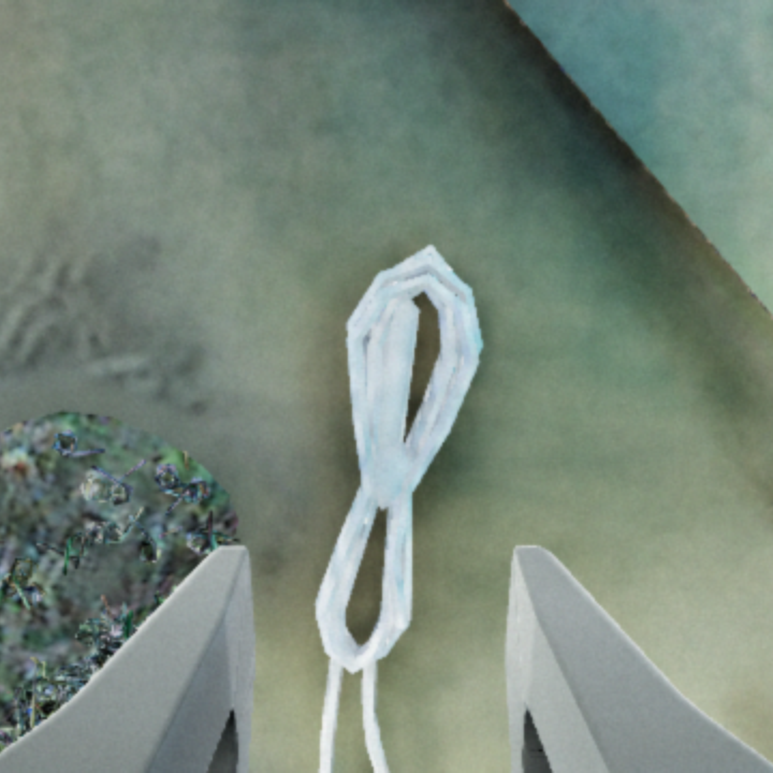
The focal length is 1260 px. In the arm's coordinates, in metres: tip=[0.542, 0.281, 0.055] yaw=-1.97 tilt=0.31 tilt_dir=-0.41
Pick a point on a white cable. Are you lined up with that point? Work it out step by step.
White cable: pixel (378, 406)
Spot straight below the gripper: (380, 485)
Offset right in the picture ≈ 0.000 m
Offset up in the picture ≈ 0.010 m
Picture right, in the arm's axes = (cos(yaw), sin(yaw)) = (cos(-1.97), sin(-1.97)) = (-0.389, -0.921)
Picture up, in the arm's axes = (-sin(yaw), cos(yaw)) = (0.921, -0.389)
Move = offset right × picture right + offset up × picture up = 0.000 × (-0.389, -0.921) + 0.010 × (0.921, -0.389) = (0.009, -0.004) m
Goal = tip + move = (0.542, 0.281) + (0.009, -0.004) = (0.551, 0.277) m
Distance to move = √(0.009² + (-0.004)²) = 0.010 m
Lined up (within 0.02 m)? 0.010 < 0.02, so yes
